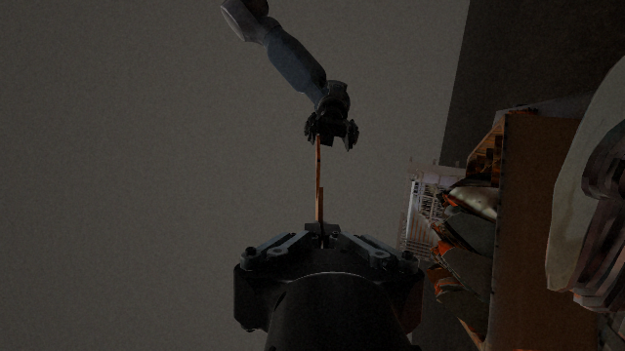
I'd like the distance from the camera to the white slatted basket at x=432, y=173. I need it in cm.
Around 74.1 centimeters
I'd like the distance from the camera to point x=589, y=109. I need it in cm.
Around 19.0 centimeters
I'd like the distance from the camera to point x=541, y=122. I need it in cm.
Around 43.4 centimeters
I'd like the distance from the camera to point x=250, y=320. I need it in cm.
Around 10.4 centimeters
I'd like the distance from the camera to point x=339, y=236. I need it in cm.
Around 15.2 centimeters
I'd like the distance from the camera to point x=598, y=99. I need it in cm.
Around 18.2 centimeters
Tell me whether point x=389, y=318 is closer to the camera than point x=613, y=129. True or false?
True
